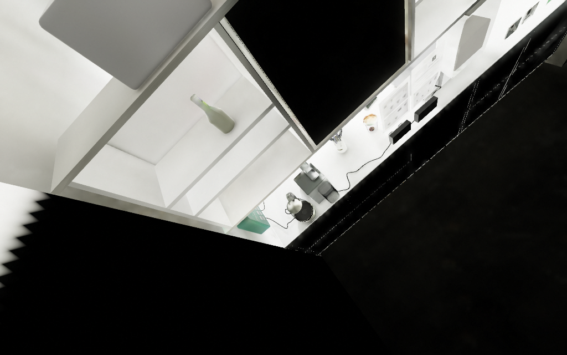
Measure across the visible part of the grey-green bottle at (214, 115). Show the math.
Physical size ≈ 17.4 cm
Edge pixels: (192, 95), (231, 130)
Size in pixels = √((231 − 192)² + (130 − 95)²) = 52 px
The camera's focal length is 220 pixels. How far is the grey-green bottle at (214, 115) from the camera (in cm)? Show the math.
Distance from the camera = focal length × physical size ÷ size in pixels = 220 × 17.4 ÷ 52 = 73.6 cm
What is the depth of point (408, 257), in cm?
206.9
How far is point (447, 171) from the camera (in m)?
2.174
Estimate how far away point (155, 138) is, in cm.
92.5
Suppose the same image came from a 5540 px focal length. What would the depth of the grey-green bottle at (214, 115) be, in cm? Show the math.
Distance from the camera = focal length × physical size ÷ size in pixels = 5540 × 17.4 ÷ 52 = 1853.8 cm
